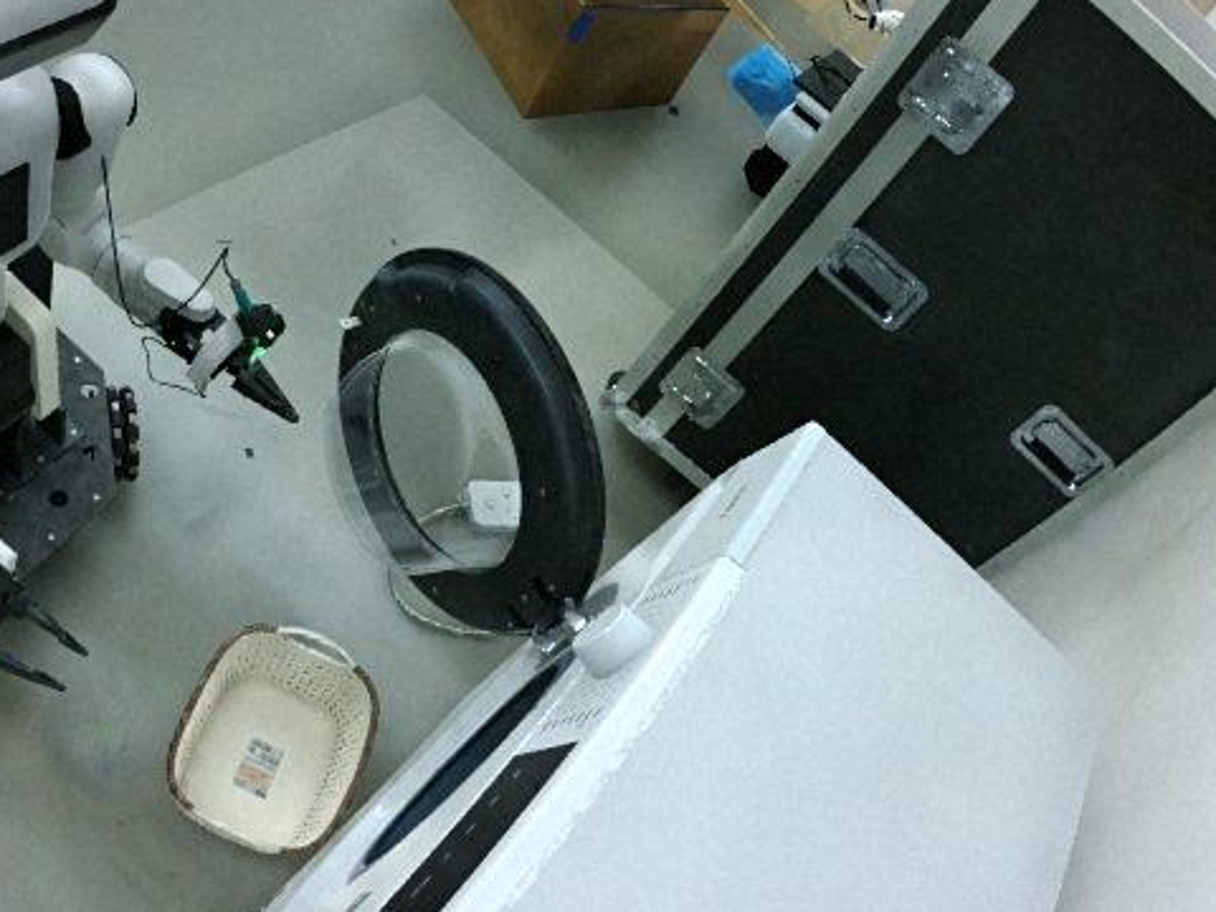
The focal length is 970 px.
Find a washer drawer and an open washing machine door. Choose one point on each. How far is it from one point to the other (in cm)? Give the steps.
Washer drawer: pixel (741, 513), depth ≈ 75.9 cm
Open washing machine door: pixel (467, 515), depth ≈ 99.6 cm
Offset in the image plane ≈ 23.9 cm
Depth offset = 99.6 - 75.9 = 23.7 cm
Total distance = sqrt(offset in the image plane^2 + depth offset^2) = sqrt(23.9^2 + 23.7^2) = 33.7 cm
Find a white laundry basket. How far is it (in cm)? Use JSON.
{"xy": [231, 779], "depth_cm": 119.8}
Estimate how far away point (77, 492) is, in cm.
121.8
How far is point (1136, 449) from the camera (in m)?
1.221
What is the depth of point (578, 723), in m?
0.597
